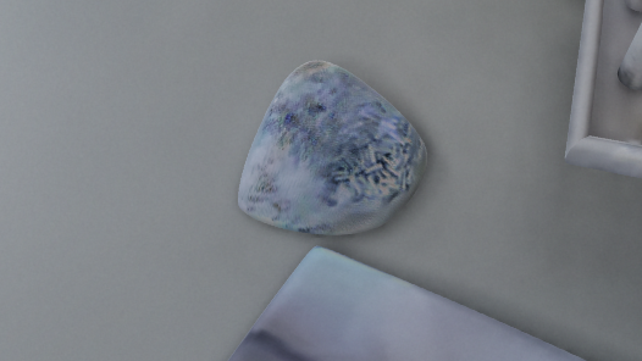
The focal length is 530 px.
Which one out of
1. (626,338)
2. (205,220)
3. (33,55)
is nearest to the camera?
(626,338)

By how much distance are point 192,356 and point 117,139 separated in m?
0.313

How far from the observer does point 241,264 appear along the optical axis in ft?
2.024

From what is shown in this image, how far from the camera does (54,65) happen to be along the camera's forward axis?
794 mm

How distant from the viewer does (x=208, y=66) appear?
765 mm

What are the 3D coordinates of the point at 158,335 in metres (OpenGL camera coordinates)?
(-0.178, -0.170, -0.588)

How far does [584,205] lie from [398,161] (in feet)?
0.734

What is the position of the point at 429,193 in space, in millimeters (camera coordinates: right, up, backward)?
(131, -16, -635)

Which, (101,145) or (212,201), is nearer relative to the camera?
(212,201)

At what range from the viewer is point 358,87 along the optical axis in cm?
65.8

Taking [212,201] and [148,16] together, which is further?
[148,16]

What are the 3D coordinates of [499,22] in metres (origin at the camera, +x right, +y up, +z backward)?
(0.258, 0.228, -0.750)

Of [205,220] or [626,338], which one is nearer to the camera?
[626,338]

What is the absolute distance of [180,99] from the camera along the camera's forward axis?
0.741 m

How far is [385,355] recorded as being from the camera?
520 millimetres

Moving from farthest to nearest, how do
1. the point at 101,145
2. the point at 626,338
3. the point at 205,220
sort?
the point at 101,145 > the point at 205,220 > the point at 626,338

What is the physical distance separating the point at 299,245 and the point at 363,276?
0.094 metres

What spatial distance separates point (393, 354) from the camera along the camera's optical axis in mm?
518

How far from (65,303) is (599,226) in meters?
0.618

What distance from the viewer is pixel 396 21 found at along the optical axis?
771 millimetres

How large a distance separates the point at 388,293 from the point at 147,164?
35.8cm

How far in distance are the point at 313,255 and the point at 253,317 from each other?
9.5 cm

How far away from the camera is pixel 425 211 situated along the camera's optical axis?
624 millimetres
